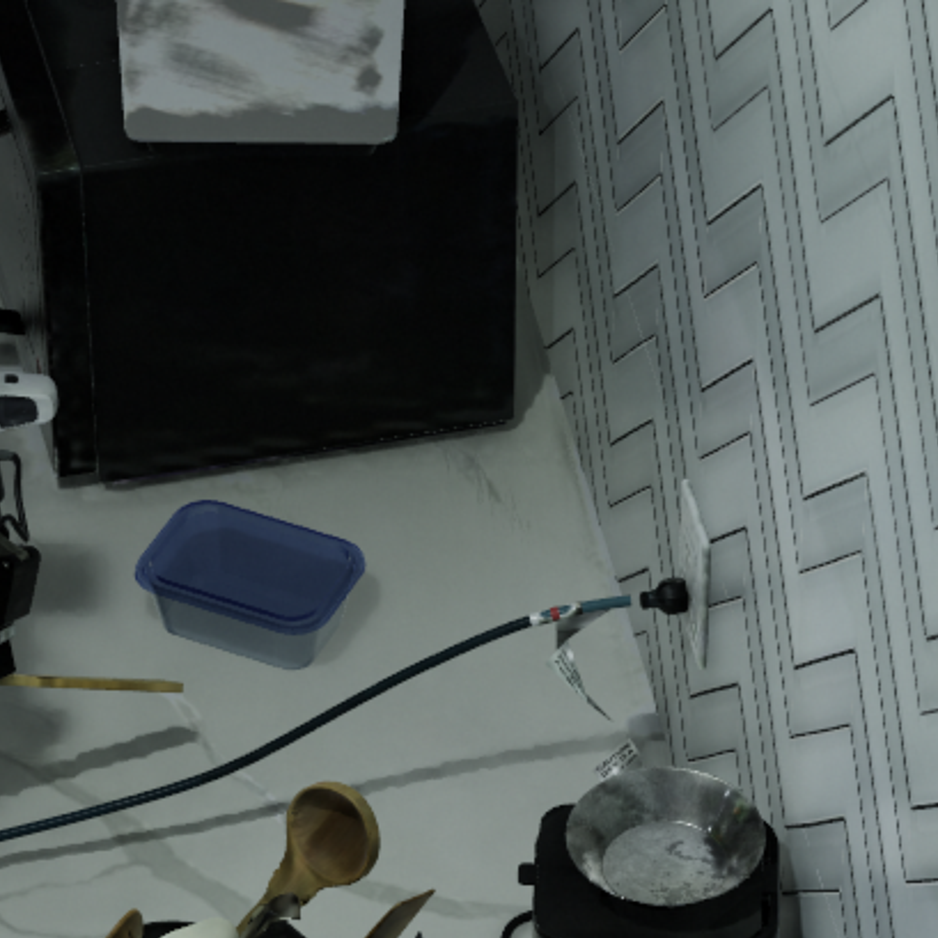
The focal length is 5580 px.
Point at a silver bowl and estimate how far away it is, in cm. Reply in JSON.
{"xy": [636, 822], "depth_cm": 385.3}
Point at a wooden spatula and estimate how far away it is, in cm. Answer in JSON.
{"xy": [150, 684], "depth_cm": 415.7}
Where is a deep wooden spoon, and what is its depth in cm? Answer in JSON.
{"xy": [331, 824], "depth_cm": 381.0}
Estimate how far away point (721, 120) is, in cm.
377.9
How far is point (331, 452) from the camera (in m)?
4.53
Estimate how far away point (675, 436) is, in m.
4.10
